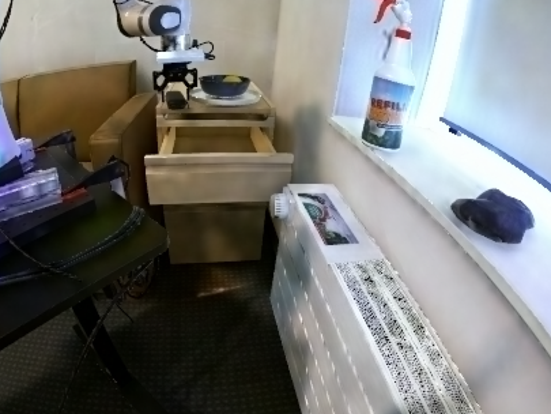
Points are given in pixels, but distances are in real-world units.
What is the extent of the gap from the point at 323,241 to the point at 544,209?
51.5 centimetres

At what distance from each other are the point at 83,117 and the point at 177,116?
0.570m

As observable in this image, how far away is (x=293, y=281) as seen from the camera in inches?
29.31

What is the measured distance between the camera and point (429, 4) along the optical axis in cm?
66.0

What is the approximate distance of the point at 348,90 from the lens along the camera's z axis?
0.768 meters

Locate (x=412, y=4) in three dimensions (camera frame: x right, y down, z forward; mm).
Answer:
(384, -563, 656)

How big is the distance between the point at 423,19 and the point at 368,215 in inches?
23.61

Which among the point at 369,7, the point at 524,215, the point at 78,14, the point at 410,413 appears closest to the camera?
the point at 410,413

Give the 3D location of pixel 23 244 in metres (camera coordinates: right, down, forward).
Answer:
(-0.319, 0.045, 0.290)

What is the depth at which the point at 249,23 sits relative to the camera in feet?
4.216

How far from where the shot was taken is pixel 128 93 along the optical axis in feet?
3.841

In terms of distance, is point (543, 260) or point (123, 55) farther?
point (123, 55)

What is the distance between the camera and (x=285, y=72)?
123.1 centimetres

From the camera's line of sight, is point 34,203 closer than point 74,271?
No

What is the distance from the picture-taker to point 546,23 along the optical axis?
0.417m

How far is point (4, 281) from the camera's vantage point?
0.229 metres

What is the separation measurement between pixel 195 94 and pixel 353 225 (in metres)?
0.766
